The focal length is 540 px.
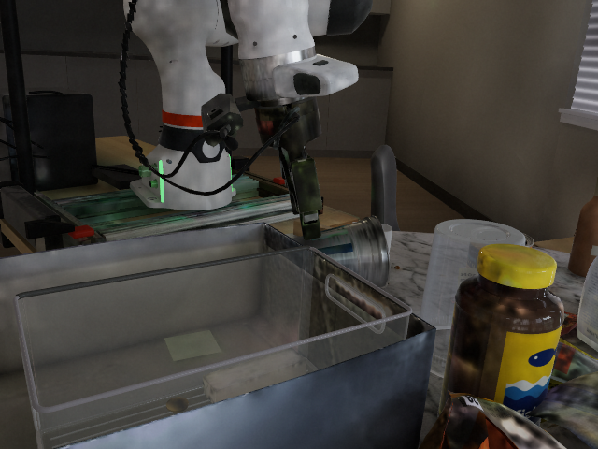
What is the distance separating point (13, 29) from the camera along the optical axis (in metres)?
0.942

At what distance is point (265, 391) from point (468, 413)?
13.9 centimetres

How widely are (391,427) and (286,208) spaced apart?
70.9 cm

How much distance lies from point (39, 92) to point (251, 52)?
61.2 cm

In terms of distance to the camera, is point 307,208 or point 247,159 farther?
point 247,159

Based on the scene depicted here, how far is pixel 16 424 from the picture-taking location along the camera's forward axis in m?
0.436

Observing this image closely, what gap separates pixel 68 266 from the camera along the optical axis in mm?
503

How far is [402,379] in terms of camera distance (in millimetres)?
379

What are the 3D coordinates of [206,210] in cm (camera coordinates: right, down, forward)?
(-17.5, -2.7, 101.1)

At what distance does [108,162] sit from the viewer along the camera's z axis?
1.508 m

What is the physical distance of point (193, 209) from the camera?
958 mm

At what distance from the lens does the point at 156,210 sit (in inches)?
42.56

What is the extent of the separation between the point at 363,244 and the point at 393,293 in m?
0.085

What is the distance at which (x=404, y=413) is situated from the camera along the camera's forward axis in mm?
395

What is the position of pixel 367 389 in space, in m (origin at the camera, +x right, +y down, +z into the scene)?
(0.046, 0.111, 0.361)

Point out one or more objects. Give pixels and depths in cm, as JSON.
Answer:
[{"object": "chair", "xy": [384, 158], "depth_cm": 147.1}]

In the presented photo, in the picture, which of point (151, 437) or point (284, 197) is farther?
point (284, 197)

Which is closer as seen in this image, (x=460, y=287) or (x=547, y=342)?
(x=547, y=342)
